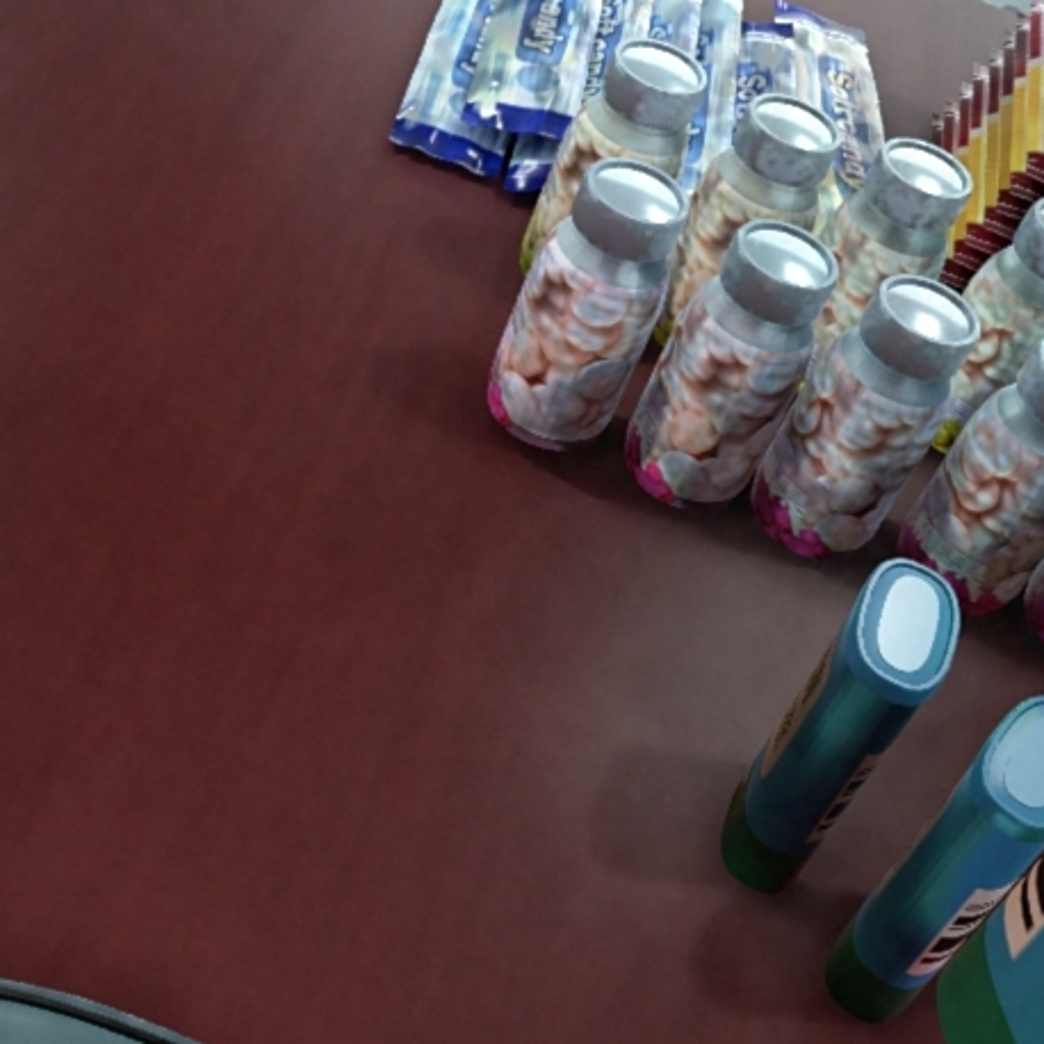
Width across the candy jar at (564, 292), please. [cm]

3.6 centimeters

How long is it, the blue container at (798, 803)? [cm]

8.5 centimeters

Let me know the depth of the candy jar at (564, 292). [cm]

48.7 centimeters

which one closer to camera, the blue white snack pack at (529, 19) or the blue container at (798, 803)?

the blue container

